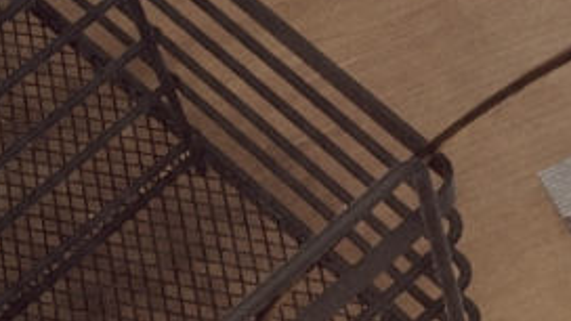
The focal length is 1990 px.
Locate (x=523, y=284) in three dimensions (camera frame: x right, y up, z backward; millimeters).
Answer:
(54, -28, -447)

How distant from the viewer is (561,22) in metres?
0.483

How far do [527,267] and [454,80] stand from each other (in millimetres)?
55

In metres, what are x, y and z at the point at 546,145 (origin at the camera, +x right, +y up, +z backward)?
(0.062, 0.003, -0.465)

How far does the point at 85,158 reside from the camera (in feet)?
1.349

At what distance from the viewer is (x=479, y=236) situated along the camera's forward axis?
0.455 metres

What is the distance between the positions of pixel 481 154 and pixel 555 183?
0.067 feet

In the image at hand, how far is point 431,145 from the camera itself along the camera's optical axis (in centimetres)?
30.5

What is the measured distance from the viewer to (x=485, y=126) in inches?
18.54

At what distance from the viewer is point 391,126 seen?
0.325 meters

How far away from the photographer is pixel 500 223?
456mm

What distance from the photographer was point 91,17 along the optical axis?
1.266ft
